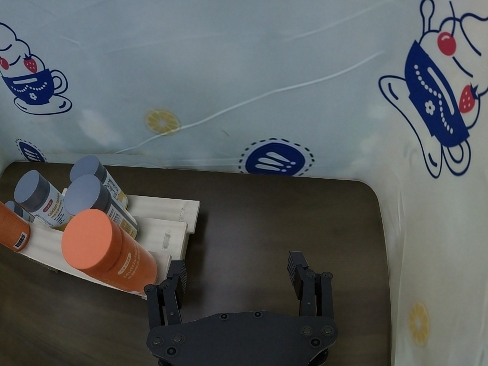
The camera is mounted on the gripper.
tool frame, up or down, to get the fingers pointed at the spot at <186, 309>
Down
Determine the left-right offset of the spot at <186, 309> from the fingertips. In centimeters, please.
Left 7cm
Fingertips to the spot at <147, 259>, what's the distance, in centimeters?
11cm
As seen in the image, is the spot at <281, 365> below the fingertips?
Yes
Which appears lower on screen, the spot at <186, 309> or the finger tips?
The spot at <186, 309>
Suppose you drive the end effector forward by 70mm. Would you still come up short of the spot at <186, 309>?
Yes
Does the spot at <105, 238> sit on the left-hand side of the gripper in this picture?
Yes
